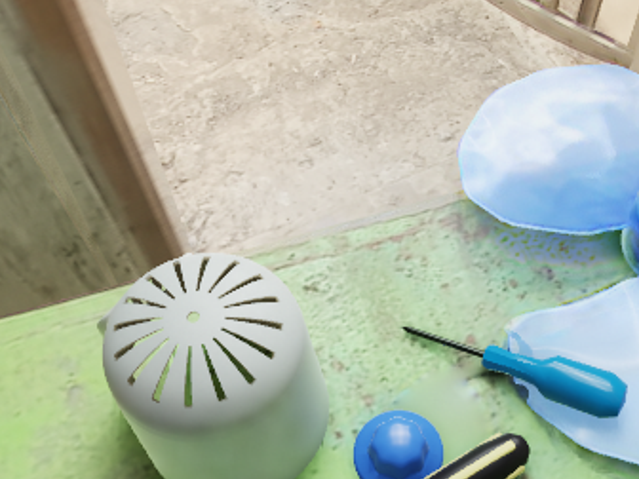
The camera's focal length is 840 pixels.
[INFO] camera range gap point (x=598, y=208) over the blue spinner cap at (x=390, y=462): 7.8cm
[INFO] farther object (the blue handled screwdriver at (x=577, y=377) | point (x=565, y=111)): Point (x=565, y=111)
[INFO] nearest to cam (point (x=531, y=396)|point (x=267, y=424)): Point (x=267, y=424)
